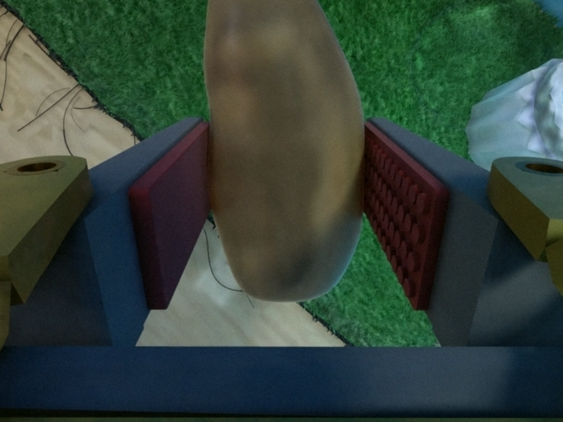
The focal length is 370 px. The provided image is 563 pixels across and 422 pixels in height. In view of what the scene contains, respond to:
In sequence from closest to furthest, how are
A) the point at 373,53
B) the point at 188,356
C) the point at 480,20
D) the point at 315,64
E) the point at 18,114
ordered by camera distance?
the point at 188,356 → the point at 315,64 → the point at 18,114 → the point at 373,53 → the point at 480,20

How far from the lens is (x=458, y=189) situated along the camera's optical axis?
0.05 metres

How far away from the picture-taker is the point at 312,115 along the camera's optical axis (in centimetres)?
8.0

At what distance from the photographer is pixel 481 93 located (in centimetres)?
30.8

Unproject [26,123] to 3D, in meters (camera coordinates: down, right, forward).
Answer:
(-0.058, -0.170, 0.249)

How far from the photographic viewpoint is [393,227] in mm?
70

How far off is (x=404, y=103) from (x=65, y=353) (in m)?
0.31

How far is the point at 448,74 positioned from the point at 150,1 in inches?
9.30

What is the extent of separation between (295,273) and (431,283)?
0.128 feet

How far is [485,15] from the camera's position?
31.3cm

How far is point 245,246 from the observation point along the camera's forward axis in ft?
0.30

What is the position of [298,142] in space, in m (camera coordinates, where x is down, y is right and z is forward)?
(-0.015, 0.004, 0.082)

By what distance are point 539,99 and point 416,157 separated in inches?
9.13

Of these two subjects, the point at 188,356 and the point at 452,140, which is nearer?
the point at 188,356

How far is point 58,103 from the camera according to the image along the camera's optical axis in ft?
0.83

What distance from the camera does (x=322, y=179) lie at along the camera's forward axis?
85 millimetres

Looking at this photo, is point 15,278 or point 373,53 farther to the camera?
point 373,53
